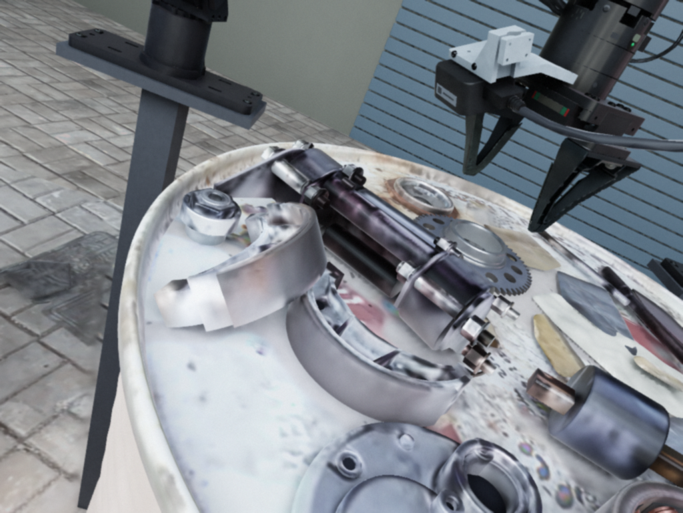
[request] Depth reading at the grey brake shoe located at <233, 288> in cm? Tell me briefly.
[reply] Estimated at 22.5 cm.
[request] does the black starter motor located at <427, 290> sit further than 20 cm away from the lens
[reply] Yep
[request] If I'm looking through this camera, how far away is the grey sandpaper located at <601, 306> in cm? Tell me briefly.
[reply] 44.5 cm from the camera.
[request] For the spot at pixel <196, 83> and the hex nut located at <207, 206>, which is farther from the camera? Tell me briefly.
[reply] The spot at pixel <196, 83> lies farther out.
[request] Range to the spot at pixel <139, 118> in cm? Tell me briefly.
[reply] Its depth is about 54.8 cm.
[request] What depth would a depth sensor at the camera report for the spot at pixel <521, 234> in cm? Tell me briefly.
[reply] Approximately 52.6 cm.
